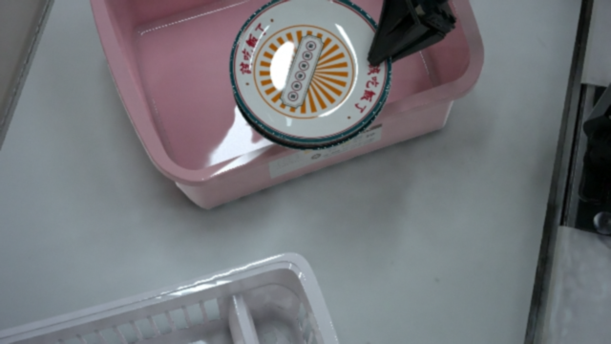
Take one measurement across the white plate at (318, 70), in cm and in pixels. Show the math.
Actual size ≈ 17.8 cm
Opposite edges: (229, 71), (391, 71)
Apparent size = 391 - 229 = 162 px
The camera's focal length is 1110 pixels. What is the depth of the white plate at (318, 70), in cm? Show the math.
Distance from the camera = focal length × actual size / apparent size = 1110 × 17.8 / 162 = 122.0 cm
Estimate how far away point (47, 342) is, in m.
1.228
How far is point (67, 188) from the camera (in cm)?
140.8
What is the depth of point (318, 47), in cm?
124.2
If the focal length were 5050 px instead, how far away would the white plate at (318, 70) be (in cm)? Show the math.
Distance from the camera = focal length × actual size / apparent size = 5050 × 17.8 / 162 = 554.9 cm
